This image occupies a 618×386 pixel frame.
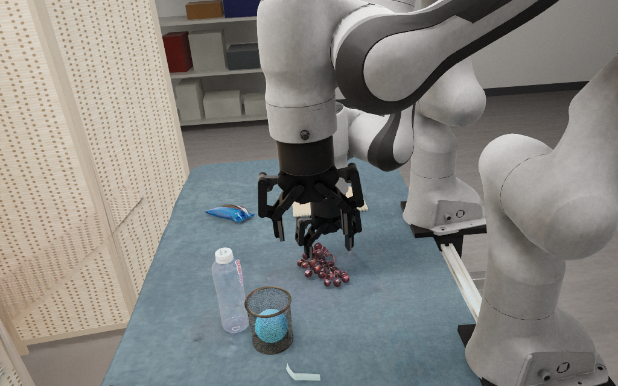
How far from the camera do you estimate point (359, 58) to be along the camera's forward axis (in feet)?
1.501

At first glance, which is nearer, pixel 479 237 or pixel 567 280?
pixel 567 280

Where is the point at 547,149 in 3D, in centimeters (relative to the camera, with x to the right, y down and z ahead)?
(33.8, -6.1, 67.1)

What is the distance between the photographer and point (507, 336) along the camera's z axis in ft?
2.437

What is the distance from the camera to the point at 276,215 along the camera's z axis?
0.659m

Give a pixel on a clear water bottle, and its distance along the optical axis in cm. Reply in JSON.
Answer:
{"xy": [229, 315], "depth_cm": 91.4}

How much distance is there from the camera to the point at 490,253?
0.731 m

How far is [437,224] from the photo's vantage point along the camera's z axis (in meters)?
1.207

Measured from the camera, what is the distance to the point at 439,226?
1.208 meters

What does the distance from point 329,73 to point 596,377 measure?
66.3cm

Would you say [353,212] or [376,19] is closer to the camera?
[376,19]

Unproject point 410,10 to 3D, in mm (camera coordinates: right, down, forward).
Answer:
(189, -342, 887)

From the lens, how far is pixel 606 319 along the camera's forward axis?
1926 mm

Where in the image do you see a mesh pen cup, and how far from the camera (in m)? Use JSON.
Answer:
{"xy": [267, 347], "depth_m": 0.898}

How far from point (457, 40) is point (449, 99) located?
57.7 centimetres

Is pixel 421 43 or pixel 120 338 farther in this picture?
pixel 120 338

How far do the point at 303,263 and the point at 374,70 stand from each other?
0.700 m

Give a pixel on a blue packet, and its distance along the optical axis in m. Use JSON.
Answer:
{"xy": [235, 215], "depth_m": 1.324}

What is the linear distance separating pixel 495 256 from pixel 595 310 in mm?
1598

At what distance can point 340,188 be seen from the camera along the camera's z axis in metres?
0.944
